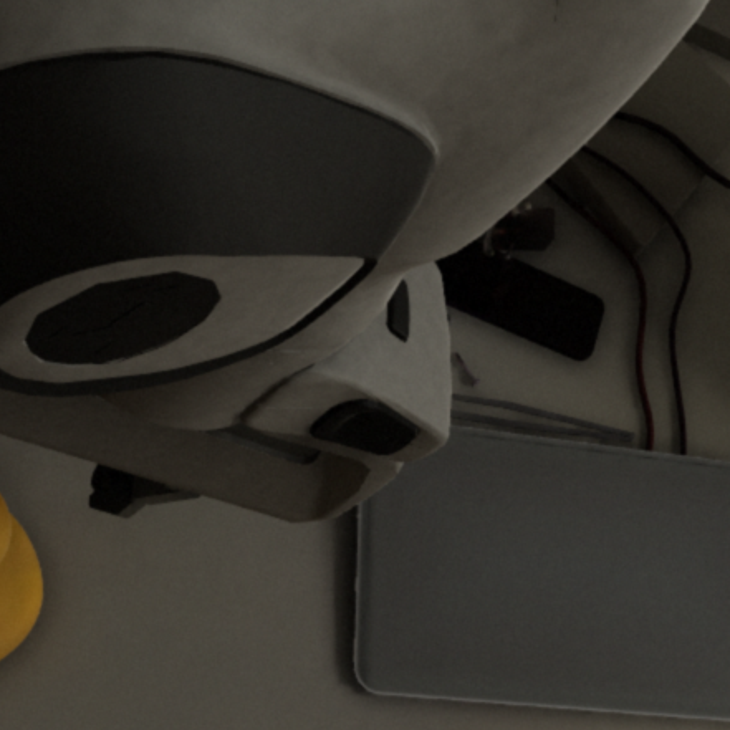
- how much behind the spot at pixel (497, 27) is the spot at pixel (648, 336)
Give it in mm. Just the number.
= 436
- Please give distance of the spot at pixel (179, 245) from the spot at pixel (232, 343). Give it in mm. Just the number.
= 52
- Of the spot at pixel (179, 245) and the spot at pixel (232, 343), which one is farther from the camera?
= spot at pixel (232, 343)
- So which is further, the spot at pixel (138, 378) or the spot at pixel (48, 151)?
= spot at pixel (138, 378)
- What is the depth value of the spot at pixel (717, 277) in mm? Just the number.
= 678
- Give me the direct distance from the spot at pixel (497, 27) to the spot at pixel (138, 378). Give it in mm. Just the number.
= 88
